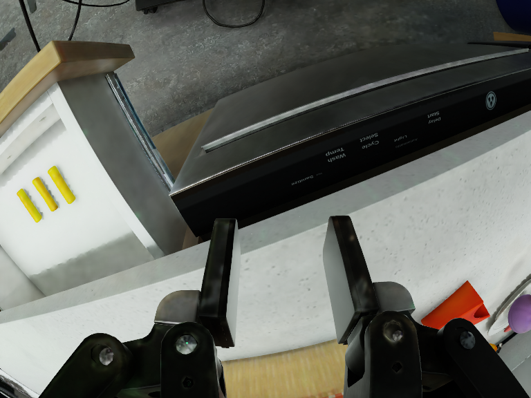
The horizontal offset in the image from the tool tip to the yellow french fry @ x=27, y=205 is 34 centimetres left.
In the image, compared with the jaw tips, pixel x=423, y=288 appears lower.
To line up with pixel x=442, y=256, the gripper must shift right.
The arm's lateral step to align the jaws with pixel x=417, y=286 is 13 centimetres right.
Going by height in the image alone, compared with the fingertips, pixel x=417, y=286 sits lower.
